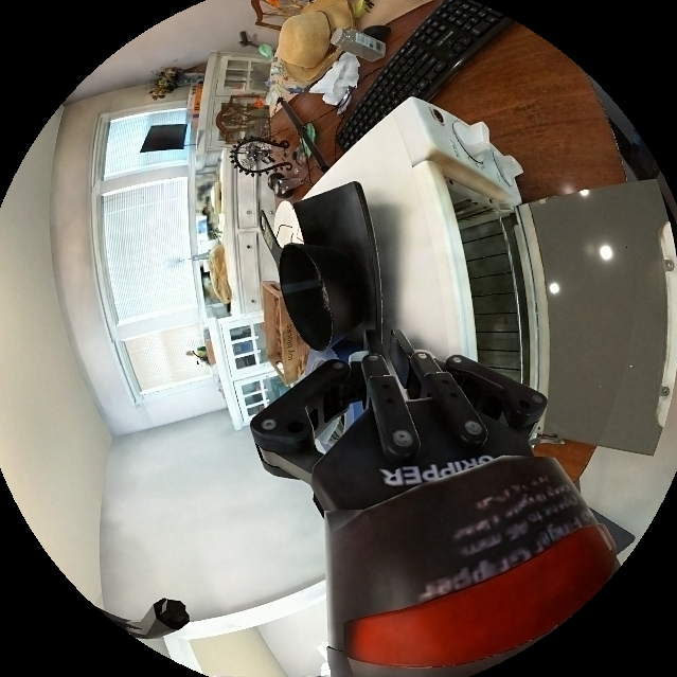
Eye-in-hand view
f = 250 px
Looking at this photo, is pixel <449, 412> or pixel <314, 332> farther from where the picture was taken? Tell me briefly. Looks like pixel <314, 332>.
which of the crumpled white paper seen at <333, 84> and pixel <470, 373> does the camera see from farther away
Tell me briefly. The crumpled white paper seen at <333, 84>, it's more distant.
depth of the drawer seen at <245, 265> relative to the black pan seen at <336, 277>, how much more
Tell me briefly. It's 1645 millimetres farther away.
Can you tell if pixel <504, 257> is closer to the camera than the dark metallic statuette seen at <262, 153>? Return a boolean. true
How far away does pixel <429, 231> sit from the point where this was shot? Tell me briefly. I'd say 137 millimetres.
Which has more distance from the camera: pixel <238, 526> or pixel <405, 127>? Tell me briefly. The more distant is pixel <238, 526>.
